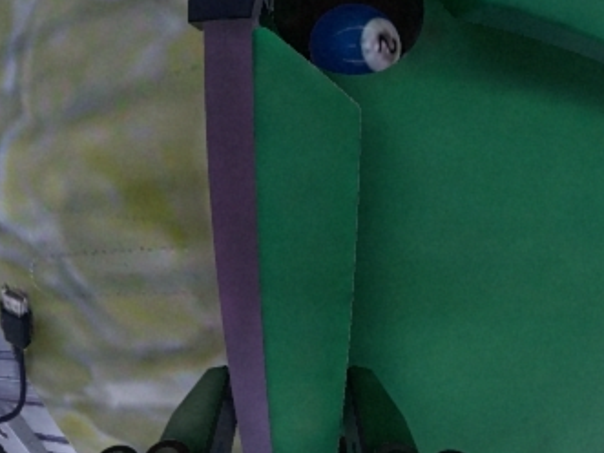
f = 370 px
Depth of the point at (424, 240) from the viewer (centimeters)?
8.9 cm
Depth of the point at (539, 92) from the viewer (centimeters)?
7.6 cm
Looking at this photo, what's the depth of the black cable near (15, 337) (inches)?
6.0 in
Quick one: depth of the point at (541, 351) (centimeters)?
10.1 cm
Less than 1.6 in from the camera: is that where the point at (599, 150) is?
no
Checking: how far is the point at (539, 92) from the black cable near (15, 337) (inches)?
9.9 in
